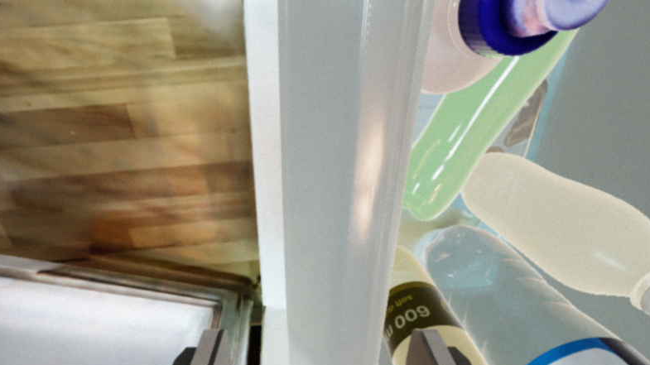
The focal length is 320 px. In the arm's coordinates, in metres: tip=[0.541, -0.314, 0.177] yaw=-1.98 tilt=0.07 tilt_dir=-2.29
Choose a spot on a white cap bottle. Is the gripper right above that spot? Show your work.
White cap bottle: at (579, 248)
Where the gripper would land: (290, 154)
Gap right in the picture ≈ 0.164 m
Gap up in the picture ≈ -0.013 m
Picture right, in the arm's axes = (cos(yaw), sin(yaw)) = (cos(-1.98), sin(-1.98)) = (-0.398, -0.917)
Picture up, in the arm's axes = (-sin(yaw), cos(yaw)) = (0.917, -0.398)
Move = gap right × picture right + gap up × picture up = 0.164 × (-0.398, -0.917) + (-0.013) × (0.917, -0.398) = (-0.077, -0.145) m
Goal = tip + move = (0.541, -0.314) + (-0.077, -0.145) = (0.464, -0.459) m
Distance to move = √((-0.077)² + (-0.145)²) = 0.164 m
Lined up (within 0.02 m)? 0.164 ≥ 0.02, so no
